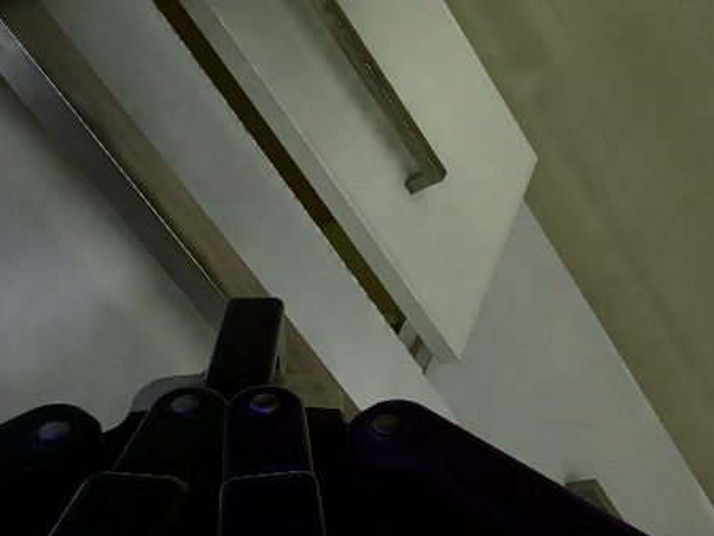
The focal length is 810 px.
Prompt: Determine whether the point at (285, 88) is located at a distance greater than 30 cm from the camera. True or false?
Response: True.

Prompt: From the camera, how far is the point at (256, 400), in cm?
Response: 12 cm.

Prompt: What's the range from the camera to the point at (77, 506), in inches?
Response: 4 in.

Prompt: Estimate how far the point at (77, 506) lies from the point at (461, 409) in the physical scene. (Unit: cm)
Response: 60 cm.

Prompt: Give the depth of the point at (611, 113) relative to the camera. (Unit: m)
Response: 0.91 m.

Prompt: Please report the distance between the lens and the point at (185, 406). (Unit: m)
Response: 0.12 m.

